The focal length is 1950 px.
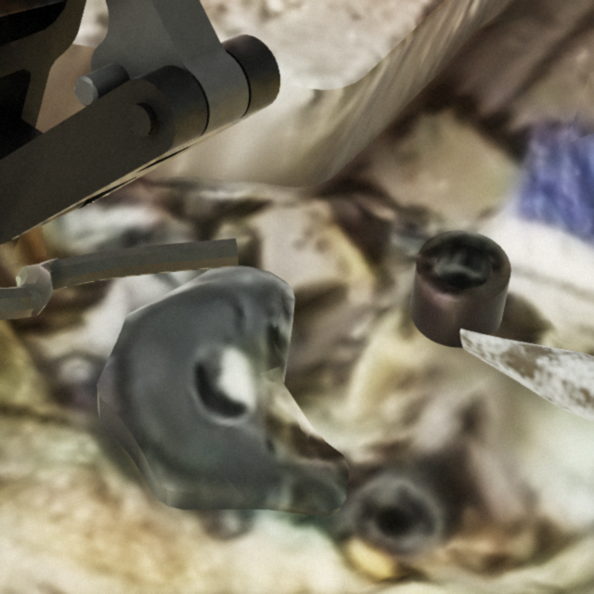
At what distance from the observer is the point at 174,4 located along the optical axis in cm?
29.3

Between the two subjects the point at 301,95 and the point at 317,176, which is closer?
the point at 301,95

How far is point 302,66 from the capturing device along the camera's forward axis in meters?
0.494

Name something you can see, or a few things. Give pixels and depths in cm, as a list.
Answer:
- small black bushing (465, 267): 51.0 cm

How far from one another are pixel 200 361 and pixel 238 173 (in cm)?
6.4

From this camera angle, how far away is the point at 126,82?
289mm

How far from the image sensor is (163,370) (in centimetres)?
48.2

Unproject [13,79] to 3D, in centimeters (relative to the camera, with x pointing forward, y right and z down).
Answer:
(33.7, -4.9, -3.8)

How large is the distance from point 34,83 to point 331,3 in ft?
0.600

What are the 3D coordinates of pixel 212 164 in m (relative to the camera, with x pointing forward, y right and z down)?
(0.526, -0.023, -0.036)

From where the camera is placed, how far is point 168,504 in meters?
0.484

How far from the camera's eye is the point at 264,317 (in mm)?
501

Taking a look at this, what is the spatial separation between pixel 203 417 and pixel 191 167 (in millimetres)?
78

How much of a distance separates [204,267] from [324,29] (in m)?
0.124

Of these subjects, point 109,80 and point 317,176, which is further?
point 317,176

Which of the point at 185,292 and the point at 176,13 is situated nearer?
the point at 176,13

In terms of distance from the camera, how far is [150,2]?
291 mm

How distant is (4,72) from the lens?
32.7 cm
